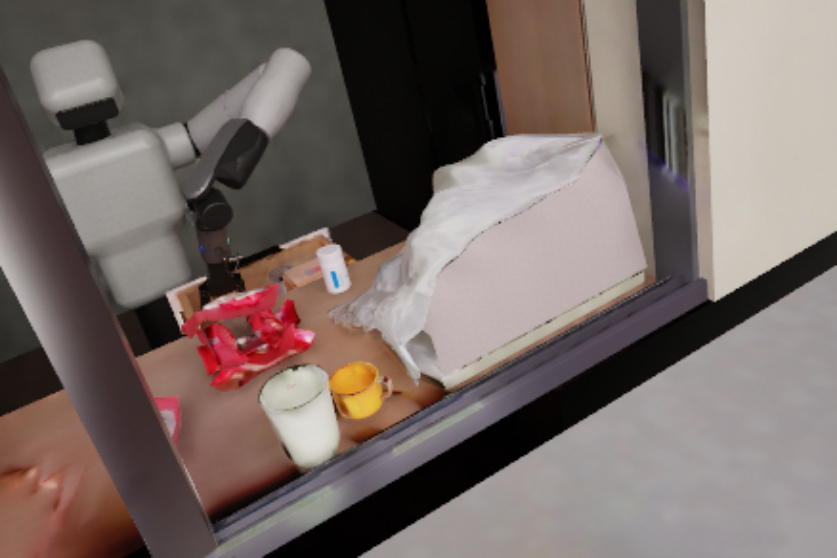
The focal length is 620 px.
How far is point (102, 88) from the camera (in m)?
1.217
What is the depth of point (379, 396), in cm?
82.6
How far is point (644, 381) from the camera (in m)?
0.885
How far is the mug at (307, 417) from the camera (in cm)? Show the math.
Real size: about 12.3 cm
Edges: (283, 368), (328, 459)
Size in the image = sqrt((328 - 283)^2 + (459 - 368)^2) = 102 px
Distance = focal length * real size / size in the image = 620 * 12.3 / 102 = 74.8 cm
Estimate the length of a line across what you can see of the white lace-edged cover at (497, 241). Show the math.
Real size: about 48.2 cm
Edges: (344, 324), (621, 175)
Size in the image = sqrt((621 - 344)^2 + (324 - 175)^2) = 315 px
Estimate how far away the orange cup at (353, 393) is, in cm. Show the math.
Real size: about 7.4 cm
Edges: (338, 409), (378, 369)
Size in the image = sqrt((378 - 338)^2 + (409 - 369)^2) = 57 px
Distance = focal length * real size / size in the image = 620 * 7.4 / 57 = 80.5 cm
